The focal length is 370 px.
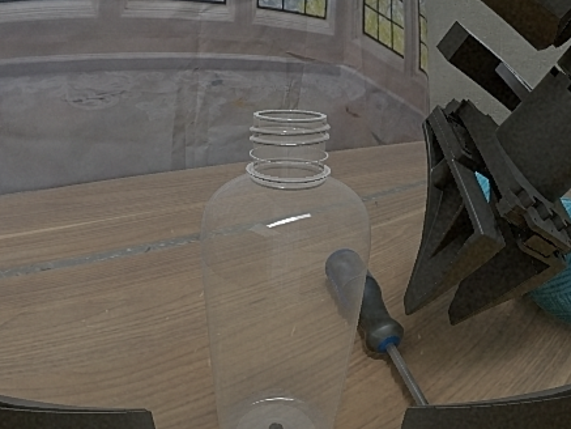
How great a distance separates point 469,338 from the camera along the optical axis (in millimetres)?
256

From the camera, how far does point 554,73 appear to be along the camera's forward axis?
0.503ft

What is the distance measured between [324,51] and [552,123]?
636 millimetres

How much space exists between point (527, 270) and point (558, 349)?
0.376ft

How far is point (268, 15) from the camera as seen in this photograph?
1.993 ft

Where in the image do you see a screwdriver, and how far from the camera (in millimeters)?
(380, 327), 235 millimeters

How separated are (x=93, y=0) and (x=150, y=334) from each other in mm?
489

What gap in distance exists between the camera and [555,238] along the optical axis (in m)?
0.155

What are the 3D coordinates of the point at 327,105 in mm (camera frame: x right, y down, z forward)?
(92, -234, 764)

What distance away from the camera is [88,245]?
14.53 inches

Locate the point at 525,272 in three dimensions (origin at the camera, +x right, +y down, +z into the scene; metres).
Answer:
(0.144, 0.038, 0.188)

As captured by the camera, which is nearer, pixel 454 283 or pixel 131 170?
pixel 454 283

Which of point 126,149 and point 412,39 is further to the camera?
point 412,39

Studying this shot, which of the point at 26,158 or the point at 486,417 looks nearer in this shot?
the point at 486,417

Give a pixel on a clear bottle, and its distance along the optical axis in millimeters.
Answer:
[311,240], 105 millimeters

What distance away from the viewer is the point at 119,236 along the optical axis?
39.6 centimetres

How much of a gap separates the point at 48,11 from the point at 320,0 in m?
0.518

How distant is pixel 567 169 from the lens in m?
0.150

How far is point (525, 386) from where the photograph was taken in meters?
0.201
